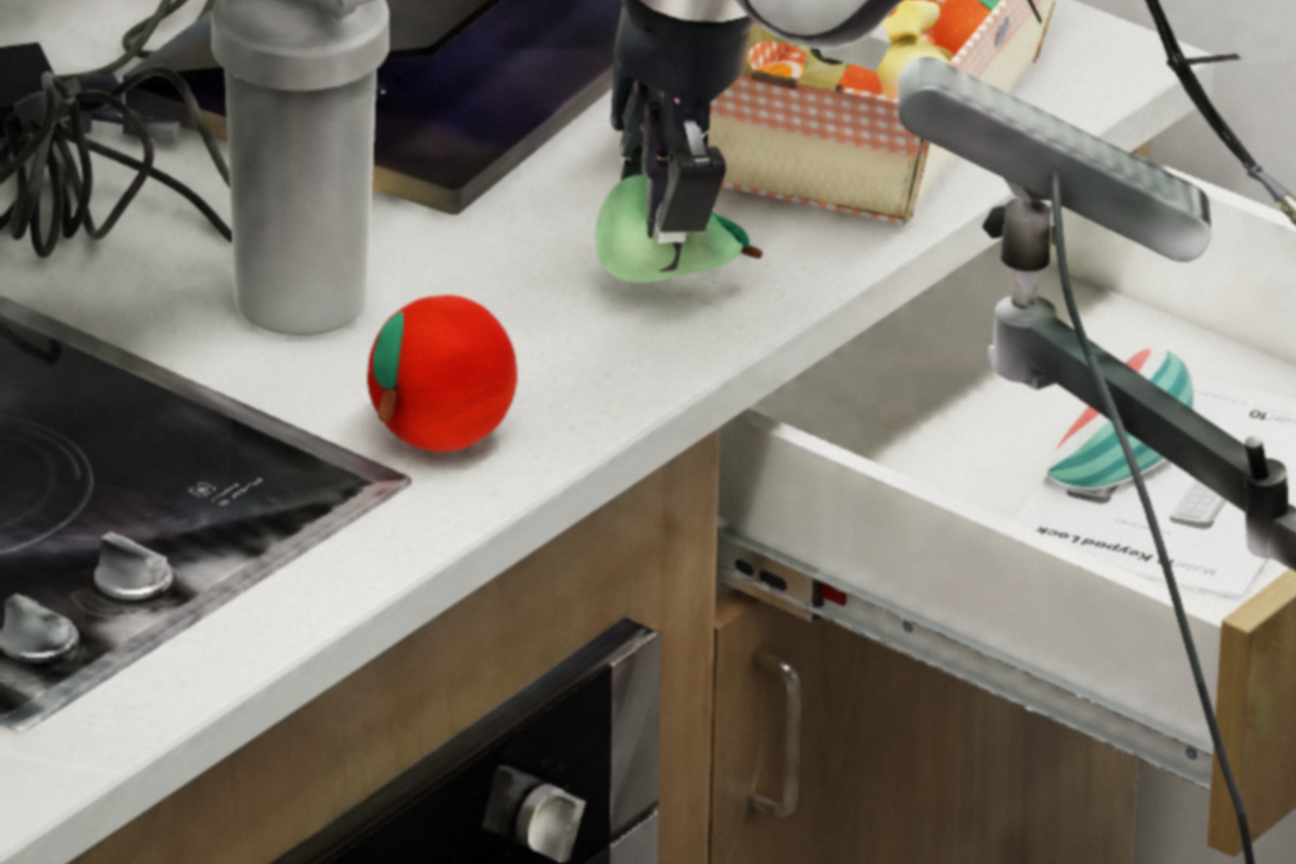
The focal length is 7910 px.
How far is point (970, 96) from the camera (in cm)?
395.2
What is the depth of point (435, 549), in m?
4.284
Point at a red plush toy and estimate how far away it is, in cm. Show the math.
Location: (461, 388)
Opposite edges: (442, 294), (442, 452)
Apparent size = 452 - 294 = 158 px
Actual size ≈ 8.6 cm
Distance from the camera = focal length × actual size / apparent size = 7910 × 8.6 / 158 = 430.5 cm
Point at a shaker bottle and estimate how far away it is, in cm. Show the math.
Location: (287, 286)
Opposite edges: (230, 202), (371, 202)
Apparent size = 371 - 230 = 141 px
Actual size ≈ 7.9 cm
Distance from the camera = focal length × actual size / apparent size = 7910 × 7.9 / 141 = 443.2 cm
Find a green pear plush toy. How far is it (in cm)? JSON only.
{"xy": [626, 210], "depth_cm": 446.3}
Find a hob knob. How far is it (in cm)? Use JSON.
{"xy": [40, 623], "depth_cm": 416.6}
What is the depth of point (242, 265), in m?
4.453
